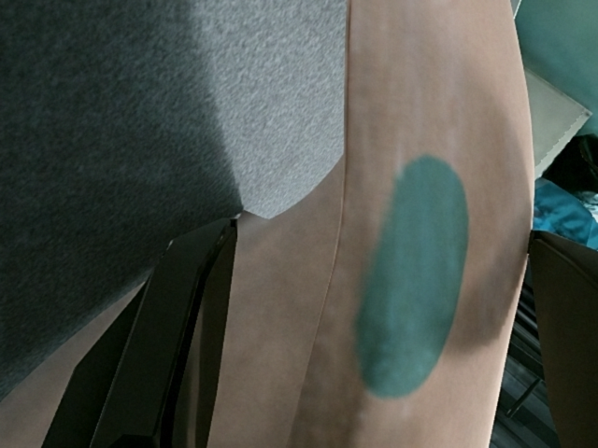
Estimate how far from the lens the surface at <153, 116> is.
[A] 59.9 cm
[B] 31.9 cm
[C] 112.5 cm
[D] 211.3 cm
[B]
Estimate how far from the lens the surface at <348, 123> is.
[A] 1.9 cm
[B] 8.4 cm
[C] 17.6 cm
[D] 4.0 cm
[B]
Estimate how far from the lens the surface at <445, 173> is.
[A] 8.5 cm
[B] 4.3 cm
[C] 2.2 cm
[A]
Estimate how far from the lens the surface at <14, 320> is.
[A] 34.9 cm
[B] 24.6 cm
[A]
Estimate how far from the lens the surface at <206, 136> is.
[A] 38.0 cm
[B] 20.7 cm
[A]
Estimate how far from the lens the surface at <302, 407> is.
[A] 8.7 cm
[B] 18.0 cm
[A]
